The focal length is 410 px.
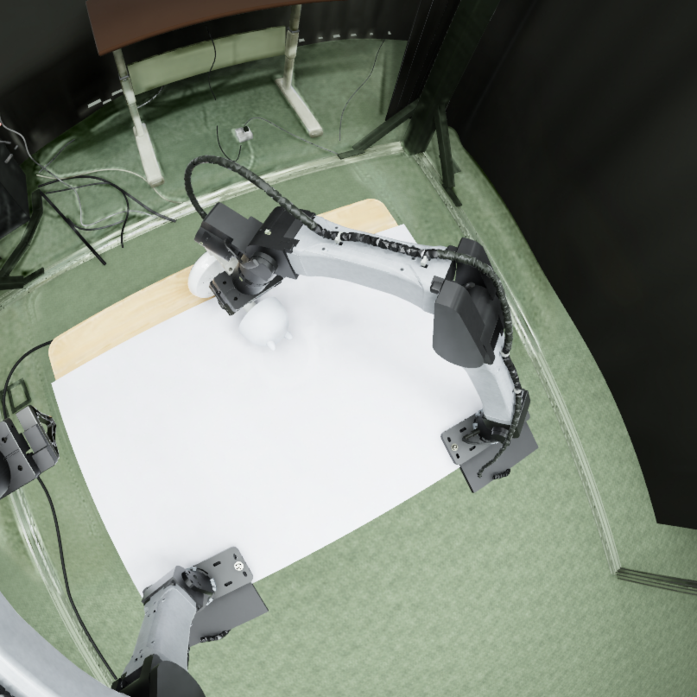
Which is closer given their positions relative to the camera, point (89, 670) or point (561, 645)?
point (89, 670)

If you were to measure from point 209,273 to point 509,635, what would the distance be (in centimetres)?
151.7

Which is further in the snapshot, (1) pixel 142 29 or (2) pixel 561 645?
(2) pixel 561 645

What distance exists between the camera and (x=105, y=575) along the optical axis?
0.998 metres

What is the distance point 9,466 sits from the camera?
0.911 feet

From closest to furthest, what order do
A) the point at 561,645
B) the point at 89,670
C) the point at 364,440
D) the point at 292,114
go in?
the point at 364,440 → the point at 89,670 → the point at 561,645 → the point at 292,114

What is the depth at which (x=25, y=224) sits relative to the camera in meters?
1.314

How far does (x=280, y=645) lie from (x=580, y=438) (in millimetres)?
1366

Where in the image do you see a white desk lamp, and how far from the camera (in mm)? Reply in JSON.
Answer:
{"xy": [268, 317], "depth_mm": 659}

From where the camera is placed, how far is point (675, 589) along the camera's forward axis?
92.2 centimetres

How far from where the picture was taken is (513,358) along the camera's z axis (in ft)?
4.822

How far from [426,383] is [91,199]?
1541 mm

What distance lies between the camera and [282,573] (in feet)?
3.637

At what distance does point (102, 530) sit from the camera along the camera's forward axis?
1044 mm

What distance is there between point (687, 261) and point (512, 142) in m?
0.884

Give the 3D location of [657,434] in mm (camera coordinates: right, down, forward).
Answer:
(1257, 304, 1284)

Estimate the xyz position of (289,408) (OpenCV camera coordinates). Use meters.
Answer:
(-0.104, 0.104, 0.705)

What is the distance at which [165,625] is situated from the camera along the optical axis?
0.347m
